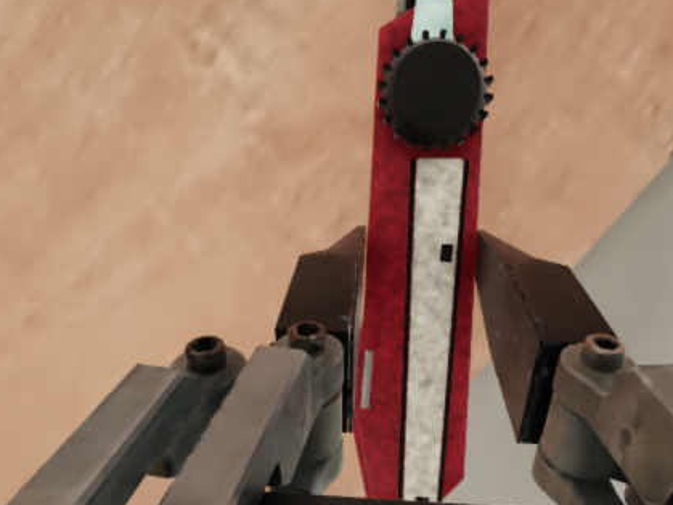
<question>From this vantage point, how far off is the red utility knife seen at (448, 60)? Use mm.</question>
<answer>115mm</answer>
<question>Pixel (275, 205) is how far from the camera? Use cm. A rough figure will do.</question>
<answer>20cm</answer>
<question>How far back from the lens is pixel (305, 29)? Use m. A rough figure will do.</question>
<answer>0.20m</answer>
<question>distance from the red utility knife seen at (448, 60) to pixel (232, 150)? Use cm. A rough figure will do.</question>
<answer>11cm</answer>
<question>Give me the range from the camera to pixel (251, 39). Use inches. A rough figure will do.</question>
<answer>8in</answer>
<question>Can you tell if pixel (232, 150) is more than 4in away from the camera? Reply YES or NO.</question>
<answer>YES</answer>
